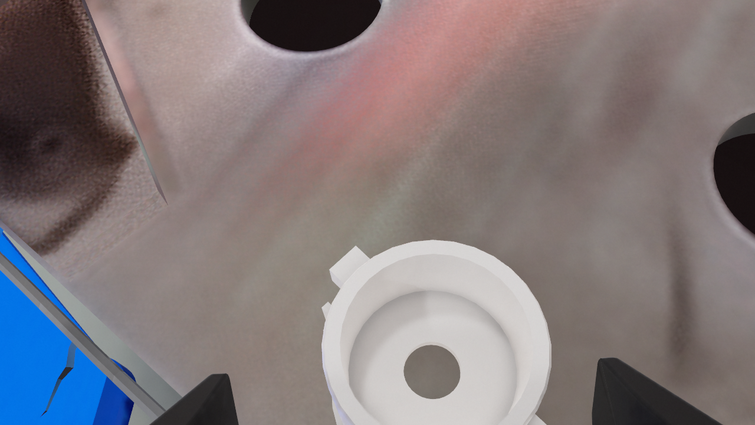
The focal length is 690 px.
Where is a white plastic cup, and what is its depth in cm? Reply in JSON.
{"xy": [371, 355], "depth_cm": 12.2}
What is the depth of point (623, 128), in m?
0.172
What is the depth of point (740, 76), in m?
0.177
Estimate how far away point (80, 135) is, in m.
0.167
